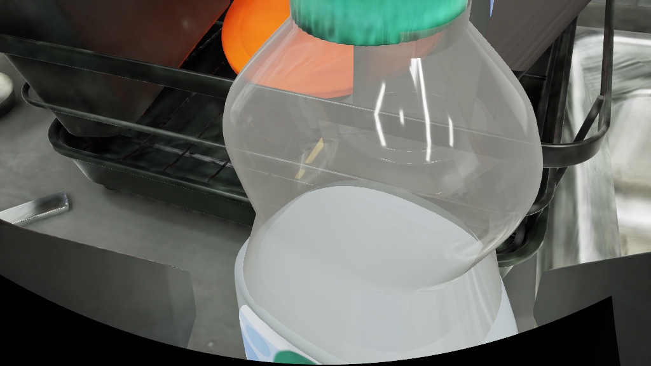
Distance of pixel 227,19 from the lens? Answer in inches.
It's 15.8 in away.

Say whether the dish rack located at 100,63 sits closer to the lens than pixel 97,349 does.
No.

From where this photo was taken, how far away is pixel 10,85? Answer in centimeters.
Depth: 44.2 cm.

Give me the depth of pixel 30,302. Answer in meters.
Pixel 30,302 sits about 0.016 m away.

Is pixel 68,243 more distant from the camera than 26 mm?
Yes.

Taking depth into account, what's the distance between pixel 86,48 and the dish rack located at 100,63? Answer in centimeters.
3.8 cm

